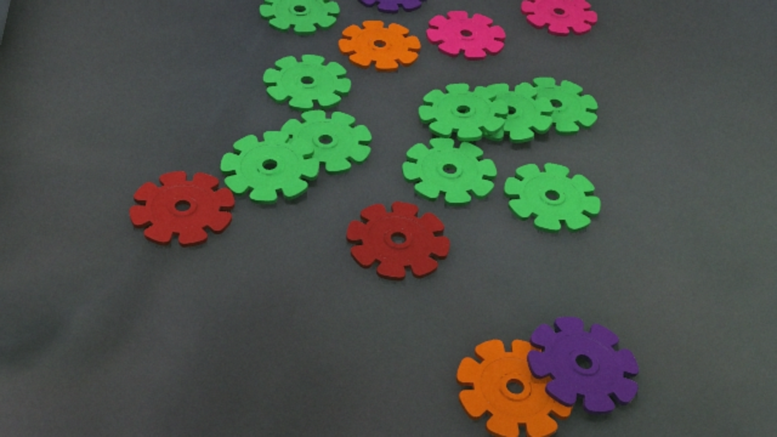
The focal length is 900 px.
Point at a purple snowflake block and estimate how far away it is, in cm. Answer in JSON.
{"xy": [607, 362], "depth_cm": 25.3}
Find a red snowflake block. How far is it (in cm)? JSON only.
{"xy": [378, 253], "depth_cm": 27.5}
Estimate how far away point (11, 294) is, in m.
0.254
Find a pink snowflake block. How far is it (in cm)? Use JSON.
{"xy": [476, 50], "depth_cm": 35.5}
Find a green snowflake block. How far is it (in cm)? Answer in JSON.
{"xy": [268, 188], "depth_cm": 28.9}
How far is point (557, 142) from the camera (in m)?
0.323
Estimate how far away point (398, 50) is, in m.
0.351
